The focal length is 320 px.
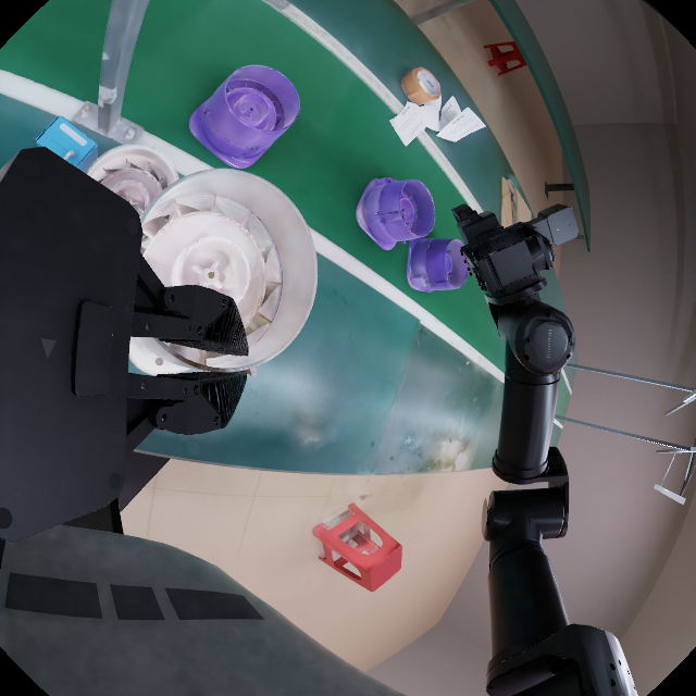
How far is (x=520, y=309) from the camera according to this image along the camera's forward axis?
329mm

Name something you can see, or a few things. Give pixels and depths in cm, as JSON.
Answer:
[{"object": "white papers", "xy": [419, 119], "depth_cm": 65.3}, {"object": "white ring", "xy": [286, 230], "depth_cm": 20.9}, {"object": "purple plastic component", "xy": [390, 204], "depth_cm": 54.1}]

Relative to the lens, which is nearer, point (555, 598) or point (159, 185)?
point (555, 598)

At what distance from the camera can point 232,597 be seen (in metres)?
0.129

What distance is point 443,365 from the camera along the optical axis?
876 millimetres

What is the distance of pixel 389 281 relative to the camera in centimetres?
68.1

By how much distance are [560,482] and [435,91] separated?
0.915m

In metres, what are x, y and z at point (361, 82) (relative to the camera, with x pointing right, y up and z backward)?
(0.031, 0.597, -0.533)

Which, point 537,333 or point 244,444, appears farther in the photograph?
point 244,444

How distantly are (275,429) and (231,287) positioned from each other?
372 mm

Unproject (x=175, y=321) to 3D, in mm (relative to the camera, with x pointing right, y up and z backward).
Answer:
(-66, 10, -109)

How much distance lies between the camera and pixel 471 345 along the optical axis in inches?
39.09

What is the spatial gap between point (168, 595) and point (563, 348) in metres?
0.385

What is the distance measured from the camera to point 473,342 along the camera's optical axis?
1.001 metres

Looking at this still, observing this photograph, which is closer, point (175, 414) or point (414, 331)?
point (175, 414)

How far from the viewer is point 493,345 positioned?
112.5 centimetres

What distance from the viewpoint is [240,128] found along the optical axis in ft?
1.075

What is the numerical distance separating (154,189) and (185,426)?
1.135ft
